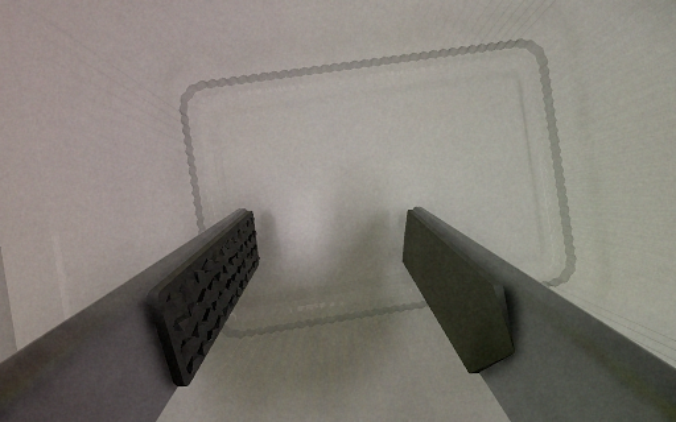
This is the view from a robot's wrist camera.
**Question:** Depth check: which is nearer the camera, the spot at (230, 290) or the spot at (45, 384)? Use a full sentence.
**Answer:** Weighing the spot at (230, 290) against the spot at (45, 384) for camera distance, the nearer is the spot at (45, 384).

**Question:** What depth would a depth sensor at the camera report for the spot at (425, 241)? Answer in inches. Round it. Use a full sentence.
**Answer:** The z-distance from the camera to the spot at (425, 241) is 3 inches.

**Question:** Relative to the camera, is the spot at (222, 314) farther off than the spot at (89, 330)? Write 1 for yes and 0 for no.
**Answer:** 1

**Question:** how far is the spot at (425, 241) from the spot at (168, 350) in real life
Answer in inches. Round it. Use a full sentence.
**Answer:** Measured in 3D, the distance from the spot at (168, 350) to the spot at (425, 241) is 3 inches.

